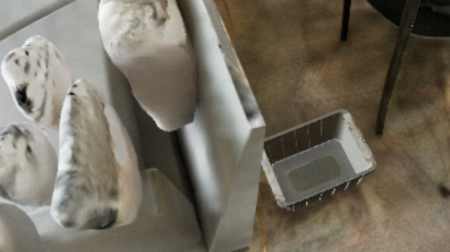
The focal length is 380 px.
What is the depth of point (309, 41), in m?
1.536
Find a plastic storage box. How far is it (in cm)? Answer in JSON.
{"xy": [290, 170], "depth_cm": 131.8}
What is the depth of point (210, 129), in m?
0.766
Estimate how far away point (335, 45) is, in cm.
150.0
